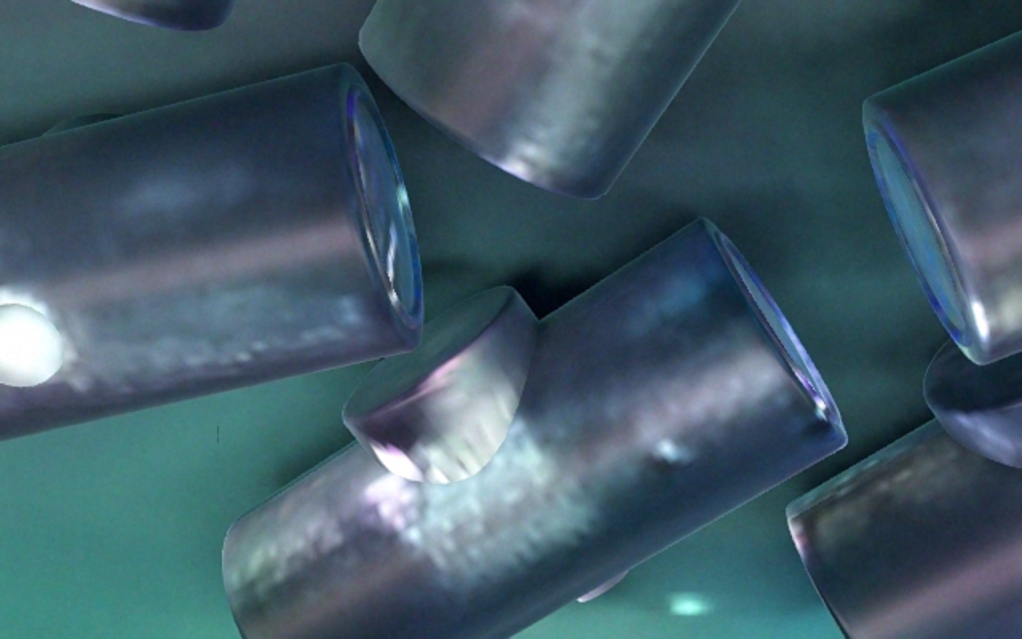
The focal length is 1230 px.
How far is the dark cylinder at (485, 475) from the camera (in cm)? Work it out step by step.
Physical size ≈ 11.1 cm
Edge pixels: (236, 626), (774, 300)
Size in pixels = √((774 − 236)² + (626 − 300)²) = 629 px
Depth = focal length × physical size ÷ size in pixels = 1230 × 11.1 ÷ 629 = 21.7 cm
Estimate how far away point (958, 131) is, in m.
0.180
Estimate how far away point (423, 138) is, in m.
0.227
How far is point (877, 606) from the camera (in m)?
0.221
